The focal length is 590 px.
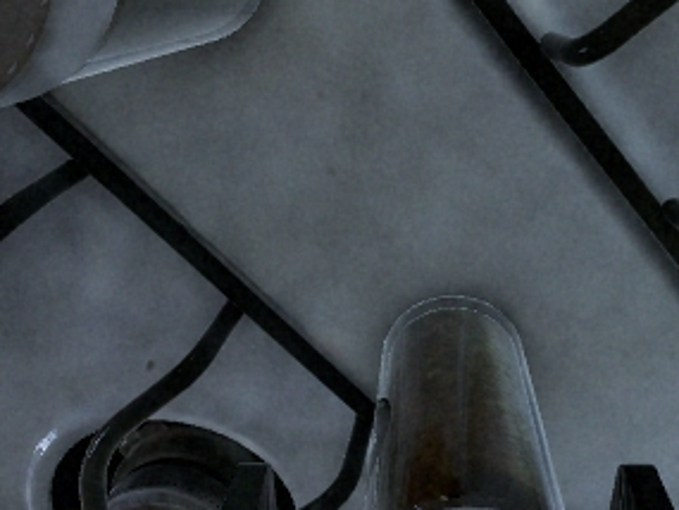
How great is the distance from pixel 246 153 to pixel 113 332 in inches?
3.96

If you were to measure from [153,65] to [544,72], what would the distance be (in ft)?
0.329

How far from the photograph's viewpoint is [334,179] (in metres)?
0.163

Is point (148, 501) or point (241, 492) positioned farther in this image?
point (148, 501)

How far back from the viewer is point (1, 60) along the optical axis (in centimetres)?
6.7

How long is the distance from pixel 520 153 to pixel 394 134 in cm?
3.5

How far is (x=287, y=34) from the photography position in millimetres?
148

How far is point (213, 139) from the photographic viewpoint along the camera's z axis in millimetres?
163

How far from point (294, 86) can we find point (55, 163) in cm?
9.2

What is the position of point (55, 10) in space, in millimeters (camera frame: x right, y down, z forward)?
(-29, -26, 64)

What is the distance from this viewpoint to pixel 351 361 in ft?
0.620

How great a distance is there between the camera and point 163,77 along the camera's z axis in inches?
6.22

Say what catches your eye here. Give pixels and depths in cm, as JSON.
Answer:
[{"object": "spice shaker", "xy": [427, 425], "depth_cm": 12.5}]

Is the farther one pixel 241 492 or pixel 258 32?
pixel 258 32

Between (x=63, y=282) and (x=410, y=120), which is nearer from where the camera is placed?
(x=410, y=120)

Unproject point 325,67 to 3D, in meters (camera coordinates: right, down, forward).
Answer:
(-0.003, -0.048, 0.150)

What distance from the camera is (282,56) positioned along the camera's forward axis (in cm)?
15.1

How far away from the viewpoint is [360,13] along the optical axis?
0.470 ft
